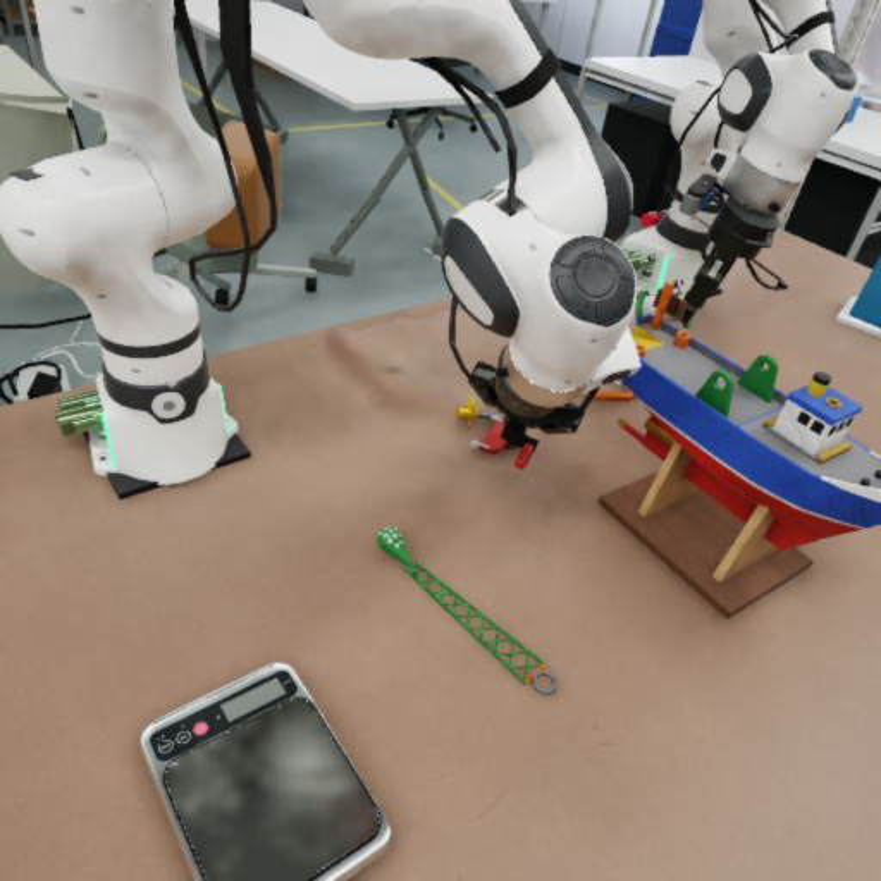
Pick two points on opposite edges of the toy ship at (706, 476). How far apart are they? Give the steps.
Actual size ≈ 24.7 cm
Edge pixels: (645, 545), (782, 392)
Size in pixels = √((782 − 645)² + (545 − 392)²) = 205 px
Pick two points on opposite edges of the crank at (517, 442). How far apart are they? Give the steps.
Actual size ≈ 4.7 cm
Edge pixels: (504, 428), (530, 457)
Size in pixels = √((530 − 504)² + (457 − 428)²) = 39 px
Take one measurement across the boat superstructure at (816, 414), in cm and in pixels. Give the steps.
Actual size ≈ 7.7 cm
Edge pixels: (795, 448), (834, 389)
Size in pixels = √((834 − 795)² + (448 − 389)²) = 71 px
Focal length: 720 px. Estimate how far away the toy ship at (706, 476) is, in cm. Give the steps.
Distance from the camera = focal length × actual size ÷ size in pixels = 720 × 24.7 ÷ 205 = 86.8 cm
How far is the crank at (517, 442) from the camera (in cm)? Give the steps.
Distance from the camera = focal length × actual size ÷ size in pixels = 720 × 4.7 ÷ 39 = 86.8 cm
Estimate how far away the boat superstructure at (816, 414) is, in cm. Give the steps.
Distance from the camera = focal length × actual size ÷ size in pixels = 720 × 7.7 ÷ 71 = 78.1 cm
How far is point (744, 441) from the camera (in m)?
0.781
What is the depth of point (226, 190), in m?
0.776
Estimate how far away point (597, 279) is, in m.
0.541
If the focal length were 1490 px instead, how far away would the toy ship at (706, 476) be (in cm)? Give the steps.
Distance from the camera = focal length × actual size ÷ size in pixels = 1490 × 24.7 ÷ 205 = 179.5 cm
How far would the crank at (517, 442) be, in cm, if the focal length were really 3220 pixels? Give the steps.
Distance from the camera = focal length × actual size ÷ size in pixels = 3220 × 4.7 ÷ 39 = 388.1 cm
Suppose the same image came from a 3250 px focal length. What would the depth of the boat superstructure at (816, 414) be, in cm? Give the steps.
Distance from the camera = focal length × actual size ÷ size in pixels = 3250 × 7.7 ÷ 71 = 352.5 cm
